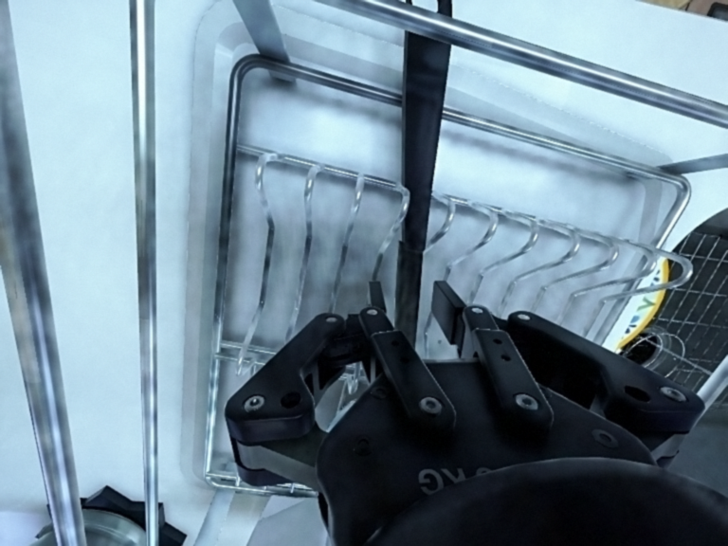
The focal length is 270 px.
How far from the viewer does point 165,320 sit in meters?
0.220

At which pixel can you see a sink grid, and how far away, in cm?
(720,236), 44.4 cm

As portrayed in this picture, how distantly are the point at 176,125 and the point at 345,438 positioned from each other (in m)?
0.208

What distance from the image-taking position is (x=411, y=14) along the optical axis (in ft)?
0.293

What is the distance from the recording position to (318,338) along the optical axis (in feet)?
0.339

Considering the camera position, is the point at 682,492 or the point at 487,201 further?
the point at 487,201

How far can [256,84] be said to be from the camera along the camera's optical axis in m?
0.167

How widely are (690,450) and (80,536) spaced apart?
830mm

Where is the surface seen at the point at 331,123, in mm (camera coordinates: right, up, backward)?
(-21, 96, -175)

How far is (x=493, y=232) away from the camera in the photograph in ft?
0.455

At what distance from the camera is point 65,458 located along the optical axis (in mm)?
97

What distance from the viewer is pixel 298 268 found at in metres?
0.206

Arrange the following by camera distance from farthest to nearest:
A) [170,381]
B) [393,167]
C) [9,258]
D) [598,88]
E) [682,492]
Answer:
[170,381]
[393,167]
[598,88]
[9,258]
[682,492]

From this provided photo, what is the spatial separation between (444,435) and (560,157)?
206 millimetres

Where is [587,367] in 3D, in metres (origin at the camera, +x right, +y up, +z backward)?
(0.078, -0.033, -0.095)

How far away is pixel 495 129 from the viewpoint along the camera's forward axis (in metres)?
0.156

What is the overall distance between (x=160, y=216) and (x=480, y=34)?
0.701 ft

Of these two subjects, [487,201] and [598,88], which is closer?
[598,88]

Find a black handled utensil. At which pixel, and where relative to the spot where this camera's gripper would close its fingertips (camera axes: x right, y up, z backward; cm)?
(415, 100), offset (-0.1, 9.6, 4.0)
